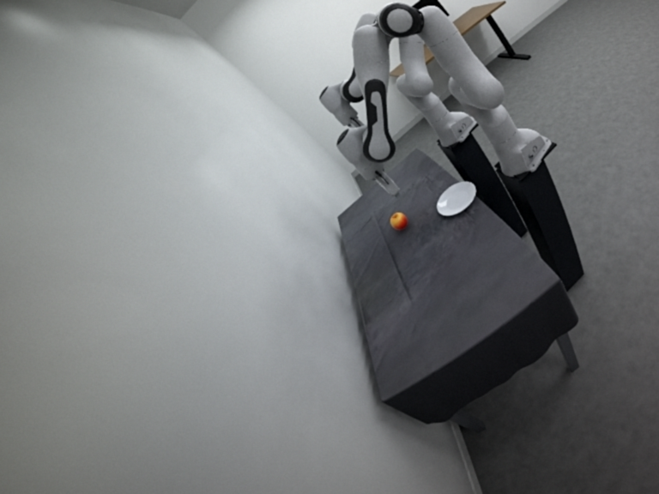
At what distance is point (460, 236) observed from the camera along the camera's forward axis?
1.063 m

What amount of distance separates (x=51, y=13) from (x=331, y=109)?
1445 mm

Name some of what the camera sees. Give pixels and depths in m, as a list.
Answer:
- white plate (462, 198): 1.164 m

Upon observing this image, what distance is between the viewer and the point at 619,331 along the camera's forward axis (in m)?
0.991

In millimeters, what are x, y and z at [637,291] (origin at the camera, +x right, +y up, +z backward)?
(1411, -202, -1003)

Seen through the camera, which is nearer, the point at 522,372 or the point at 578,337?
the point at 578,337

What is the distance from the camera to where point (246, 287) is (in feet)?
2.880

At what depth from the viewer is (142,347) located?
49.6 centimetres

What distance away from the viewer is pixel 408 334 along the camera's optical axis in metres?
0.969

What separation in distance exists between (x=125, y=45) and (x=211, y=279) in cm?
147.2

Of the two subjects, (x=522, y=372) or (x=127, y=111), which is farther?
(x=522, y=372)

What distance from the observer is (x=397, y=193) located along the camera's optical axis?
3.631 ft

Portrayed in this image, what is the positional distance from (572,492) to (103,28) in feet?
9.935

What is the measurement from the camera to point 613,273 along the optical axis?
1151 millimetres

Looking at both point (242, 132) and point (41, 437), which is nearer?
point (41, 437)

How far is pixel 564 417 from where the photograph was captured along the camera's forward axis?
985mm

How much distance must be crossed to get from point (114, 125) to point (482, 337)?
124.8cm

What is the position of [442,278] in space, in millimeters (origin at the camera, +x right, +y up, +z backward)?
(367, -102, -1011)
